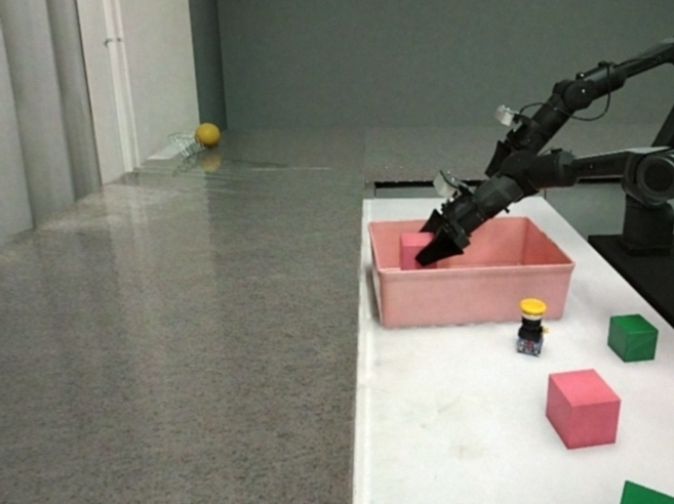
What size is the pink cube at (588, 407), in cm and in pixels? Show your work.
Real span ≈ 9.2 cm
Edge pixels: (545, 413), (620, 404)
Apparent span = sqrt((620 - 545)^2 + (413 - 404)^2) = 76 px
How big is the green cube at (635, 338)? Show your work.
Real span ≈ 6.9 cm
Edge pixels: (607, 338), (657, 338)
Apparent span = 657 - 607 = 50 px
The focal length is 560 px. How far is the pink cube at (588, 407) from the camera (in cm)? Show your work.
Depth = focal length * real span / apparent span = 560 * 9.2 / 76 = 67.8 cm
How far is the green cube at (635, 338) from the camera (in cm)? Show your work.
Depth = focal length * real span / apparent span = 560 * 6.9 / 50 = 77.3 cm
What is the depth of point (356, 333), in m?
0.694
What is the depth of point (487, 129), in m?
2.023
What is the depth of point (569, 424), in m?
0.627
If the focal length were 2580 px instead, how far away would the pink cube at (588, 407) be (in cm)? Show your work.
Depth = focal length * real span / apparent span = 2580 * 9.2 / 76 = 312.3 cm
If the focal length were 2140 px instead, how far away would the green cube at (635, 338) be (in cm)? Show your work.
Depth = focal length * real span / apparent span = 2140 * 6.9 / 50 = 295.3 cm
